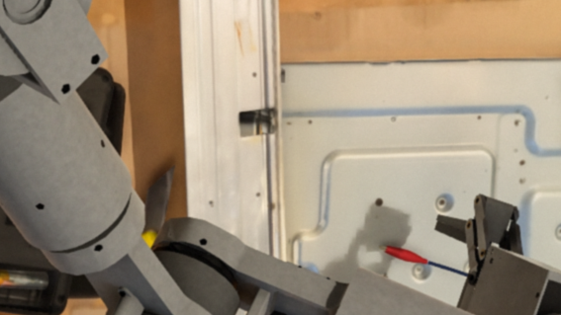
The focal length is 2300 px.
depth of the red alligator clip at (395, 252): 1.8 meters
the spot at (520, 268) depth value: 1.6 meters
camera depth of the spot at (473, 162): 1.8 meters
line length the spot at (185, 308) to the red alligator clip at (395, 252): 0.4 meters
